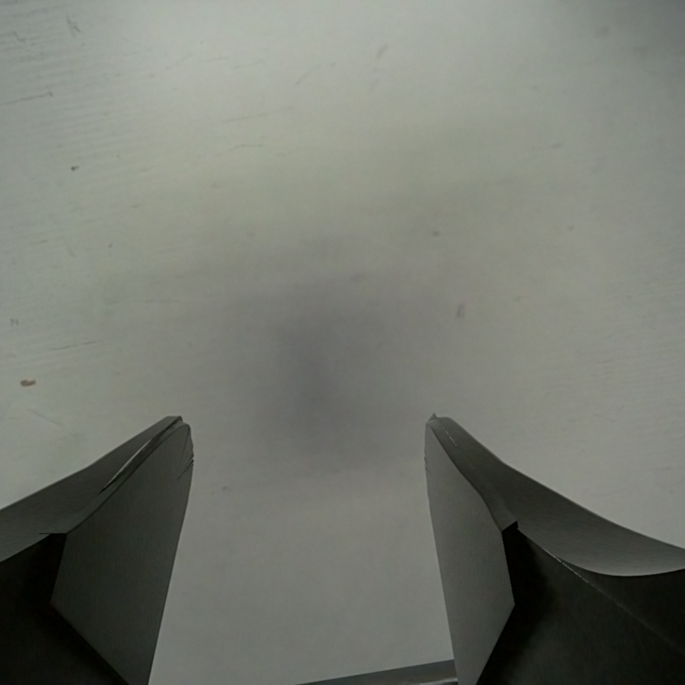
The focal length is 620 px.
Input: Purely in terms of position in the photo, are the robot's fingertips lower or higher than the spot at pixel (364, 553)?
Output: Higher
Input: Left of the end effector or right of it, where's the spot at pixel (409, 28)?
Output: Right
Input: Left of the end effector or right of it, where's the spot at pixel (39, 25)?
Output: Left
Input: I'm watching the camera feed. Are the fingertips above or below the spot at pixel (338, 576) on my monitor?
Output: Above
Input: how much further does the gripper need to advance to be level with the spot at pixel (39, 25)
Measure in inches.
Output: 7 inches
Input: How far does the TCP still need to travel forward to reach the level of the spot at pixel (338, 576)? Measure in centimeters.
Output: 4 centimeters
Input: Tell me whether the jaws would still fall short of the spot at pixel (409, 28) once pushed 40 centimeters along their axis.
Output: No
